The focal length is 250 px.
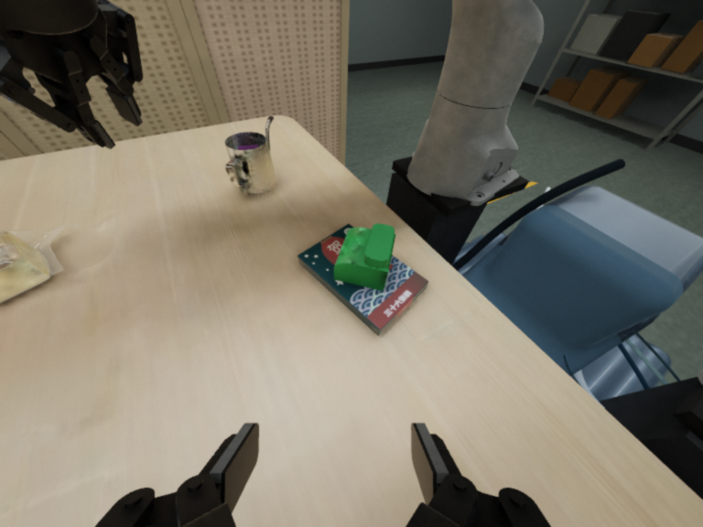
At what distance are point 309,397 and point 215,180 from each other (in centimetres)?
41.6

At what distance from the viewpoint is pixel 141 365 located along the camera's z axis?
0.251 meters

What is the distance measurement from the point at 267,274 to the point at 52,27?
0.258 m

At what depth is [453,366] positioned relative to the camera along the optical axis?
0.265 meters

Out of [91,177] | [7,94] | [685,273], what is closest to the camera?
[7,94]

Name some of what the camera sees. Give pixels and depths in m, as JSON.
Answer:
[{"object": "green block", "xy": [355, 254], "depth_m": 0.283}, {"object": "silver metal pot", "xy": [249, 168], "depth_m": 0.397}]

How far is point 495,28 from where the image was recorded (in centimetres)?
28.2

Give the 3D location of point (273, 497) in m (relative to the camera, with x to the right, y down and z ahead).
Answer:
(-0.061, 0.184, 0.194)

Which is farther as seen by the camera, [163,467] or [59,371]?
[59,371]

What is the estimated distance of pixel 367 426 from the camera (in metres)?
0.227

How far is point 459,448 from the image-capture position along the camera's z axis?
0.220m

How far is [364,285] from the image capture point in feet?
0.981

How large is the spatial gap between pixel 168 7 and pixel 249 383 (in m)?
0.967

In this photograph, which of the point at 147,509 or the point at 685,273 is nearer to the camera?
the point at 147,509

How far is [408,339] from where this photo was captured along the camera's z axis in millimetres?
281

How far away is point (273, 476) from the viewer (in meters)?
0.202

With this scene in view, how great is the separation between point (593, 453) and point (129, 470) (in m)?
0.397

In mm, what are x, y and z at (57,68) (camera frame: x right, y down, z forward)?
(-243, -161, 204)
